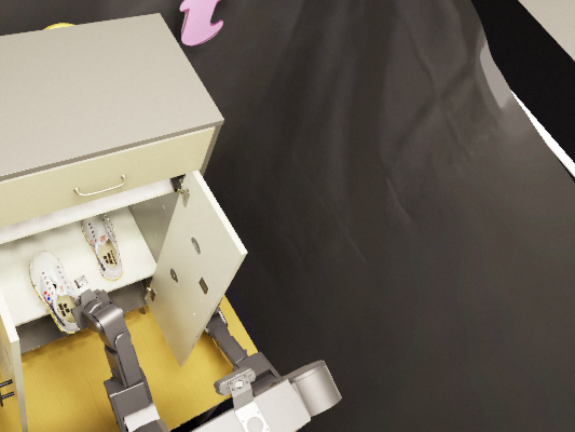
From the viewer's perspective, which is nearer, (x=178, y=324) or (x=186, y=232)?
(x=186, y=232)

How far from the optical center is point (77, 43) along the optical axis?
50.28 inches

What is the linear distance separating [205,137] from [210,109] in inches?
2.40

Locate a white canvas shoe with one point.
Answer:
(58, 289)

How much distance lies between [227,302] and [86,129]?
120.3 cm

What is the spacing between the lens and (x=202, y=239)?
58.76 inches

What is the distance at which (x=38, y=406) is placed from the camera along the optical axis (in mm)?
1880

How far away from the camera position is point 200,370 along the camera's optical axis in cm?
209.8

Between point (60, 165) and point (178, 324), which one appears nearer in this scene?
point (60, 165)

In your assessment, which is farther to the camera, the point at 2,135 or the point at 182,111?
the point at 182,111

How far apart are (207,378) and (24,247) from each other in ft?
2.442

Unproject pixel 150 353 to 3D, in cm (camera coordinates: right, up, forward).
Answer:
(-46.5, -46.6, 207.6)

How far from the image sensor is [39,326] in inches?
74.07

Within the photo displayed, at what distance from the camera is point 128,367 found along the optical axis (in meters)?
1.578

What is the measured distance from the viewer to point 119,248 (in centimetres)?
188.5

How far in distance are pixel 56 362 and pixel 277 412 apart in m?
0.896

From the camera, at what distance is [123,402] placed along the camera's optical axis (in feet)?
5.232

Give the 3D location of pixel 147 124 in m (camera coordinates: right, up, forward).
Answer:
(-0.281, 0.183, 1.227)
